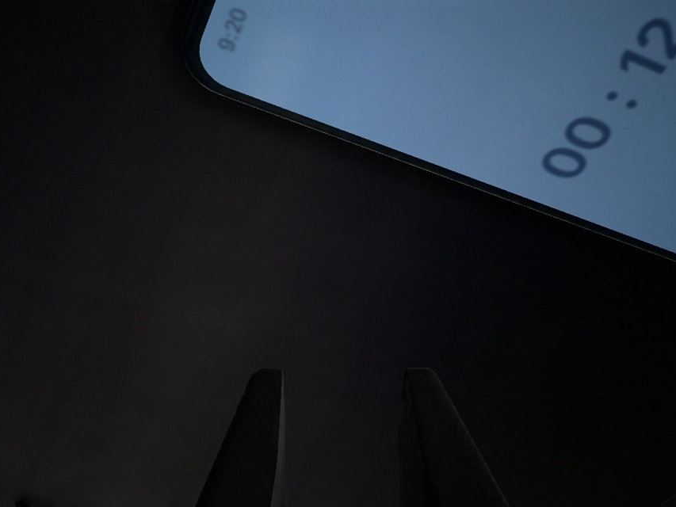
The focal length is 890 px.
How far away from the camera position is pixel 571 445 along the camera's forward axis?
24.1 centimetres

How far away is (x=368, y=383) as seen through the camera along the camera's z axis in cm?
22.2

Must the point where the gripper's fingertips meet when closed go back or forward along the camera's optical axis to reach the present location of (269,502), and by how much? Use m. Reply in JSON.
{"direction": "back", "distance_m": 0.027}

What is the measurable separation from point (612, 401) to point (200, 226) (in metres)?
0.116

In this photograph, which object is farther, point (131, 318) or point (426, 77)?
point (131, 318)

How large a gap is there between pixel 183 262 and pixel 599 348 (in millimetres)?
100

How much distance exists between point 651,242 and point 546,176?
1.13 inches

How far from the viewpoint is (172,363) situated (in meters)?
0.216

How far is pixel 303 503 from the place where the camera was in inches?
10.36

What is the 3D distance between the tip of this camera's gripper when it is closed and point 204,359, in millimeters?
114

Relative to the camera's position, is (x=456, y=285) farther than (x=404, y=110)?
Yes

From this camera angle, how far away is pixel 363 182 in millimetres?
176

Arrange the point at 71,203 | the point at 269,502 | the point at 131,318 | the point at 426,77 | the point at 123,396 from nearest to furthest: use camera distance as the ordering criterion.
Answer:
the point at 269,502 < the point at 426,77 < the point at 71,203 < the point at 131,318 < the point at 123,396

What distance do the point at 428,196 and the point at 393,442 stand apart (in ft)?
0.289

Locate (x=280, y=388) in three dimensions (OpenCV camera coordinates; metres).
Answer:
(-0.006, 0.015, 0.097)

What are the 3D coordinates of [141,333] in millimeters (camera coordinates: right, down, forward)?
(-46, 19, 209)

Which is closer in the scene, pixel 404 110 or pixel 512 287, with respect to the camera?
pixel 404 110

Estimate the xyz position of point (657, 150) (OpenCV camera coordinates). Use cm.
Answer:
(5.7, -1.8, 15.9)

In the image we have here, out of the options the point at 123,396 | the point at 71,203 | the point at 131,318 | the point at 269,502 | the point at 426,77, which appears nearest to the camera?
the point at 269,502

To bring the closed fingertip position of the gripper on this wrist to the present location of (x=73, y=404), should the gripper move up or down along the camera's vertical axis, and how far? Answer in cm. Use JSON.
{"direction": "down", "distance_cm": 2.2}

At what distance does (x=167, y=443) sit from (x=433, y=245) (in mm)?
100

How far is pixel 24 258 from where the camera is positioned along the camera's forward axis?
0.191 meters

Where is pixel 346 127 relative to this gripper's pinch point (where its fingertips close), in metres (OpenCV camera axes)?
(0.001, -0.039, 0.048)

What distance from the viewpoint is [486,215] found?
18.2 centimetres

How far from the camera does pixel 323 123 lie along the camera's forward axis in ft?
0.508

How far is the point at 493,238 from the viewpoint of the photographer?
0.187 metres

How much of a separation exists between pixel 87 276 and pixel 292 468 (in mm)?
89
